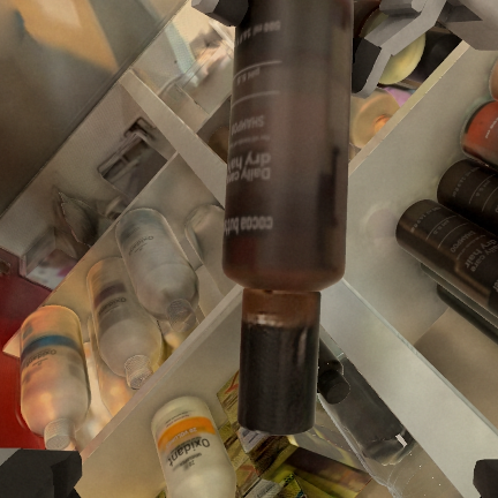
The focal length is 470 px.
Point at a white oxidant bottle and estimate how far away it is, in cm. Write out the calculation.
Pixel: (190, 430)
Edges: (160, 460), (223, 442)
Span in the image = sqrt((223 - 160)^2 + (460 - 442)^2) = 66 px
Actual span: about 6.5 cm
Depth = focal length * actual span / span in the image = 470 * 6.5 / 66 = 46.3 cm
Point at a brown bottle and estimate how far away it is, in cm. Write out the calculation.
Pixel: (296, 42)
Edges: (228, 142), (349, 146)
Span in the image = sqrt((349 - 228)^2 + (146 - 142)^2) = 121 px
Actual span: about 4.0 cm
Depth = focal length * actual span / span in the image = 470 * 4.0 / 121 = 15.5 cm
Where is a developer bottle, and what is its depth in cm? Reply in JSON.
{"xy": [54, 395], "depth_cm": 63.8}
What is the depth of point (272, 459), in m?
0.45
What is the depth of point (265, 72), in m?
0.15
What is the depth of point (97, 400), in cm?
74.4
